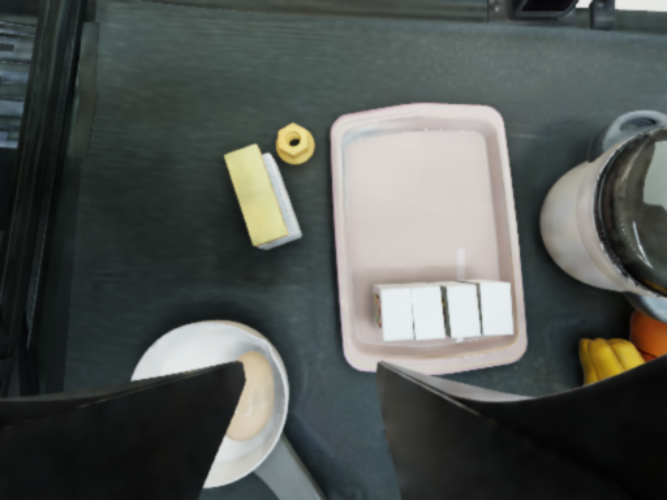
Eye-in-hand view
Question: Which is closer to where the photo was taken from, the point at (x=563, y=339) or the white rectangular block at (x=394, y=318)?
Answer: the white rectangular block at (x=394, y=318)

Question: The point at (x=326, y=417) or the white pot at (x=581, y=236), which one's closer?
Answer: the white pot at (x=581, y=236)

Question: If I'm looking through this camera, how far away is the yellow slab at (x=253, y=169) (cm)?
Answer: 18.9 cm

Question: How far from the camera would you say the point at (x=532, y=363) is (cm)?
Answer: 20.9 cm

